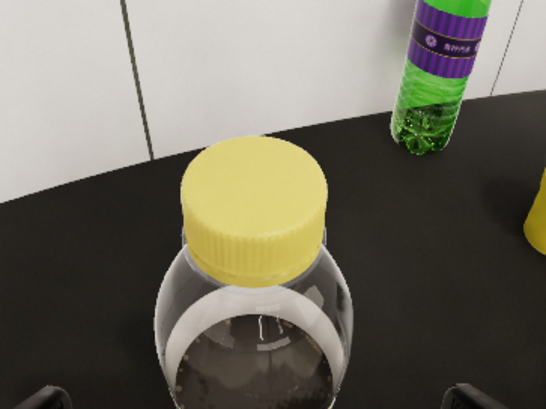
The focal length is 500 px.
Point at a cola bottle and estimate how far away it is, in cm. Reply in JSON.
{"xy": [211, 343], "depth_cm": 11.7}
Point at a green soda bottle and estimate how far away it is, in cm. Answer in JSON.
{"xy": [438, 44], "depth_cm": 35.4}
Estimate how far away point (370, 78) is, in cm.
45.9
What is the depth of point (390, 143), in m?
0.47
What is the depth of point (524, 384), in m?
0.32
